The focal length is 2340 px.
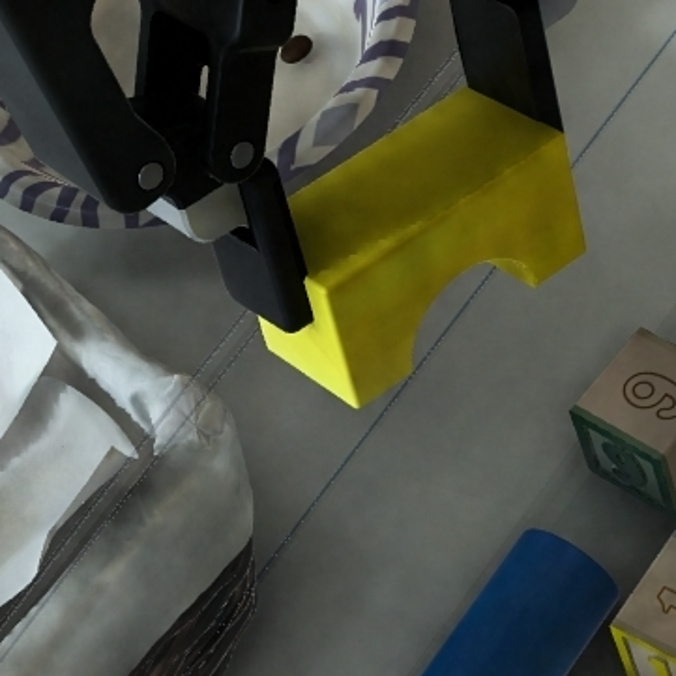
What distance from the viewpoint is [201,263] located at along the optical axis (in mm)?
703

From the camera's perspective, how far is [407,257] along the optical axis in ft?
1.43

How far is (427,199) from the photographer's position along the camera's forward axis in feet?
1.45

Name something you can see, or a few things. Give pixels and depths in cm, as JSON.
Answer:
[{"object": "yellow block", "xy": [381, 272], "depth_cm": 43.3}, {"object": "wooden number block", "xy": [622, 427], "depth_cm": 59.1}]

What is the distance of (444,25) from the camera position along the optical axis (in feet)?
2.40

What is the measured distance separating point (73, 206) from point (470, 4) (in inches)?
9.92

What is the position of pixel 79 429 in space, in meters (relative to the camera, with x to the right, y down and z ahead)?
(-0.064, 0.023, 0.585)

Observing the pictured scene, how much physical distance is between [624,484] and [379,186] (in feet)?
0.63

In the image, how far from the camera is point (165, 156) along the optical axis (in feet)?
1.30

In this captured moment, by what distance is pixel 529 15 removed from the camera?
0.44 meters

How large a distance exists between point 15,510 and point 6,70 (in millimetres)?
215

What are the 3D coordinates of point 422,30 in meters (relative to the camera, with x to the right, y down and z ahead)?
(0.026, -0.096, 0.733)

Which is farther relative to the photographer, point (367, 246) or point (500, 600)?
point (500, 600)

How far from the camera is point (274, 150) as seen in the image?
2.201 feet

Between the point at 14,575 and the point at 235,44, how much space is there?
187 millimetres

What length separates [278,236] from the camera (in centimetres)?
42.3

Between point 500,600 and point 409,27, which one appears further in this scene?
point 409,27
